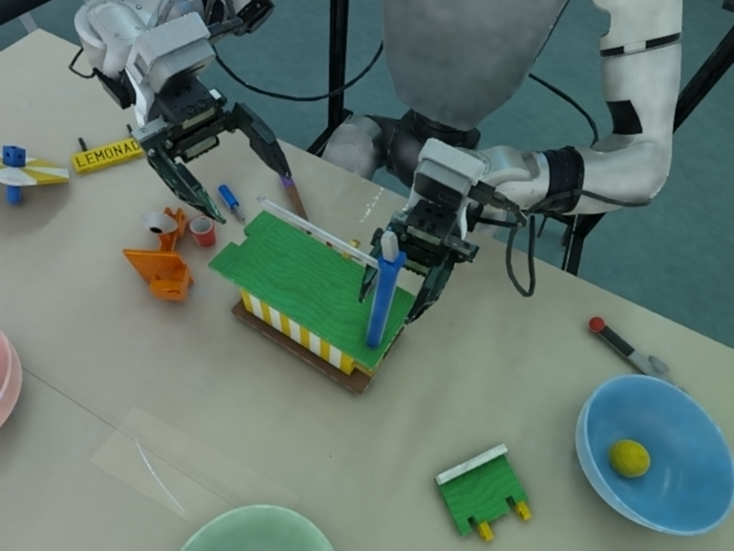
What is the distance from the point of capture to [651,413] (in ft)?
1.446

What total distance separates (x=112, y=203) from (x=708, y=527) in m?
0.676

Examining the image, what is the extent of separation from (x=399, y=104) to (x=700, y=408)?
171.6 centimetres

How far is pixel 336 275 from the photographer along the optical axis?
421mm

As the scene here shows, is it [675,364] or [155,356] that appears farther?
[675,364]

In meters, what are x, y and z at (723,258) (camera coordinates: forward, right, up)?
(1.603, 1.281, 0.060)

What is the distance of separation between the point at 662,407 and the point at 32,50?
956 mm

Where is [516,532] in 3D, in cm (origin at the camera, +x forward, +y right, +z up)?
(39.3, 13.2, -22.7)

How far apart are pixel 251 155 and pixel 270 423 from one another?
35.8 centimetres

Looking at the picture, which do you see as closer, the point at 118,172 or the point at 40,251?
the point at 40,251

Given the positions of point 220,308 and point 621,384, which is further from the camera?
point 220,308

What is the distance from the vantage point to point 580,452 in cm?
39.6

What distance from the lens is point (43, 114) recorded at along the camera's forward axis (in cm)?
60.8

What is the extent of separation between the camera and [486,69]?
20.17 inches

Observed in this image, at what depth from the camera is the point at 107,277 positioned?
488 millimetres

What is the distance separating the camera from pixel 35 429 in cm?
40.2

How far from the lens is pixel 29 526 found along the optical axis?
36.4cm
